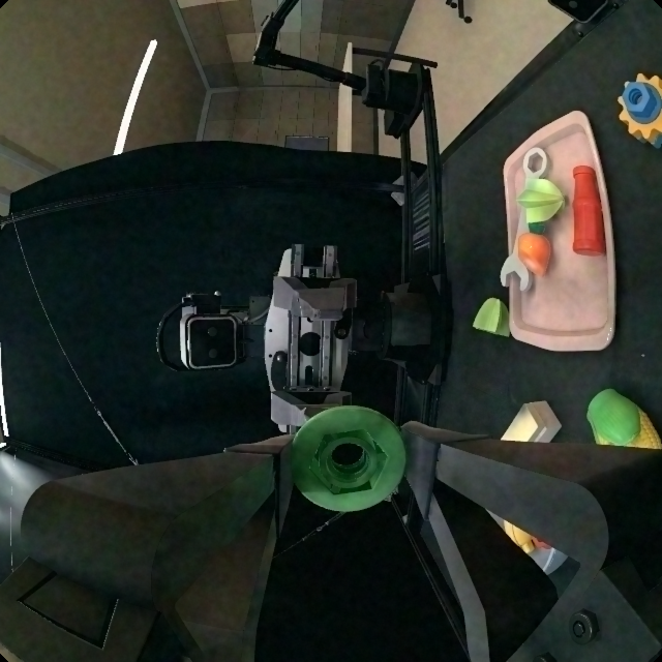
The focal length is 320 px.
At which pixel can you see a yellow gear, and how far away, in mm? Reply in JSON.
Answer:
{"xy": [631, 130], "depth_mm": 121}

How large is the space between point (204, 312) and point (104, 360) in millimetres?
648

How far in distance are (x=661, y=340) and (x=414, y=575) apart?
1.794ft

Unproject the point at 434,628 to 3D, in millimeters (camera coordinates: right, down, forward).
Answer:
(160, 457, 319)

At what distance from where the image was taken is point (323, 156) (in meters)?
0.759

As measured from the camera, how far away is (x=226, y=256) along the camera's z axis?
693 mm

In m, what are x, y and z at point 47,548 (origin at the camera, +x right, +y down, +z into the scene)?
(-0.030, 0.023, 0.018)

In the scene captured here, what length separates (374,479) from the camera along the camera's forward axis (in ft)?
0.287

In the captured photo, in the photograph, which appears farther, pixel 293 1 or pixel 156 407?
pixel 156 407

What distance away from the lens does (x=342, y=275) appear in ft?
2.450

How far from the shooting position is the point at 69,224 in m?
0.636

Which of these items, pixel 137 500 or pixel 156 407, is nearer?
pixel 137 500

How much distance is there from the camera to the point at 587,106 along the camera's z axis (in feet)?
0.558

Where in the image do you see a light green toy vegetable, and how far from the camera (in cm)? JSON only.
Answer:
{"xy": [493, 309], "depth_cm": 34.1}

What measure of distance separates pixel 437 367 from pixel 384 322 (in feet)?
0.406

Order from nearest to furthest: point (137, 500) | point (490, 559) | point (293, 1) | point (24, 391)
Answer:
1. point (137, 500)
2. point (490, 559)
3. point (293, 1)
4. point (24, 391)

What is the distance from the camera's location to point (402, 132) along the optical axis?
26.39 inches

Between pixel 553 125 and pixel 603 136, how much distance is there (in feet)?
0.198

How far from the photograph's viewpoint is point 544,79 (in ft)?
0.692
